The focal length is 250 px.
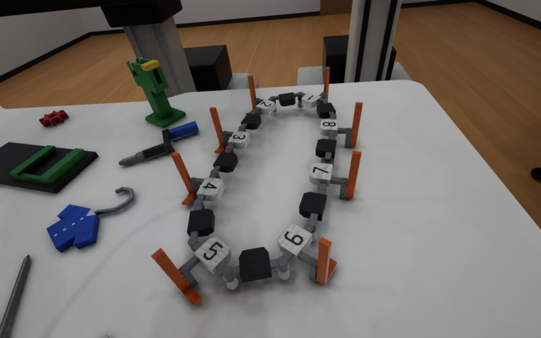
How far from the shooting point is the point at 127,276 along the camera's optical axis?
0.691ft

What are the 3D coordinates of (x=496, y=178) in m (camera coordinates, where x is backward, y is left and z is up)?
(-0.248, -0.222, -0.009)

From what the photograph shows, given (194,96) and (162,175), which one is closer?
(162,175)

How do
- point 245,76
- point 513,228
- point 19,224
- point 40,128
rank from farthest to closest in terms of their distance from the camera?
point 245,76 → point 40,128 → point 19,224 → point 513,228

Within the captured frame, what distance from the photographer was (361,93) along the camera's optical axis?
39.5cm

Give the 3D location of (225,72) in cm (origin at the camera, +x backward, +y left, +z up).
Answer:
(-118.6, 20.9, 45.5)

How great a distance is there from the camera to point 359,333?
166mm

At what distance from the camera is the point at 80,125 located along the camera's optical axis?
16.08 inches

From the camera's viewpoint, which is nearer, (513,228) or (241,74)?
(513,228)

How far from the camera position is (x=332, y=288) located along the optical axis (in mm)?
188

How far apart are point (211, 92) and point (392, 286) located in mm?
396

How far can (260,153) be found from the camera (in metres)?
0.312

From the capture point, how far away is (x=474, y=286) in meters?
0.180

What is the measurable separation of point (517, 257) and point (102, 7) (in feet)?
3.255

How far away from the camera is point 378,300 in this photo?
179mm

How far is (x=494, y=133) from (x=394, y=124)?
152.9cm

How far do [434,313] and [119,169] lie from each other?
348 mm
